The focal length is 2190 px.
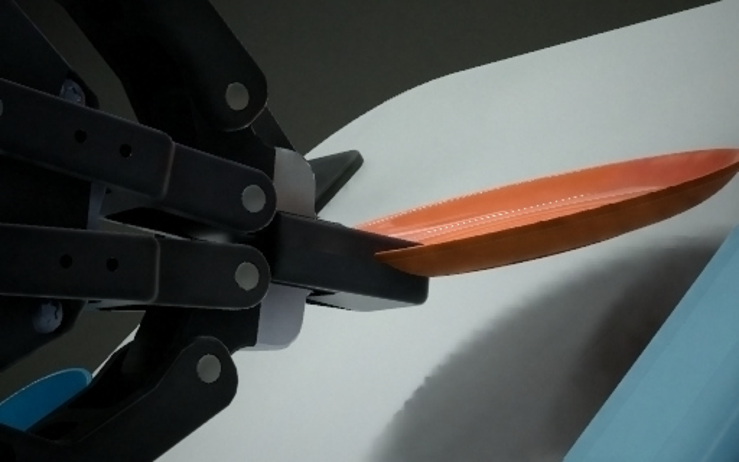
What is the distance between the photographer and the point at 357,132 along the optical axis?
0.70 meters

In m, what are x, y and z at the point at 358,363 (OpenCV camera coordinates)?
(-0.003, 0.033, 0.540)

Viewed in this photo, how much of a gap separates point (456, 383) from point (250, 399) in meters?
0.08

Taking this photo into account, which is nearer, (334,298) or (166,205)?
(166,205)

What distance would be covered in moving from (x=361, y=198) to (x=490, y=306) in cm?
12.5

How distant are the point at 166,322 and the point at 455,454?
0.305 ft

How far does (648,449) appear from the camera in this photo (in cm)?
21.7

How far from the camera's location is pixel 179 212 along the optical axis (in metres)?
0.40

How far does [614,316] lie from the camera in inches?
18.94

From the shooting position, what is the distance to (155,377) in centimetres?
38.9

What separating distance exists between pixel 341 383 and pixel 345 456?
3.9 cm

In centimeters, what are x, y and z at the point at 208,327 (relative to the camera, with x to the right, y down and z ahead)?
(-2.9, 1.8, 40.0)

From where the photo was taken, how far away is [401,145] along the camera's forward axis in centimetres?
66.1

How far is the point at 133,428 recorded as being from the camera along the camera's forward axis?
1.257ft

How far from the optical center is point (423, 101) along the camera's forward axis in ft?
2.25

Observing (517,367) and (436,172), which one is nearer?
(517,367)

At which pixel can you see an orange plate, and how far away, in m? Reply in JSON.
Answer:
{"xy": [492, 227], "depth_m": 0.479}

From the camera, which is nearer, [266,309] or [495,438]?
[266,309]
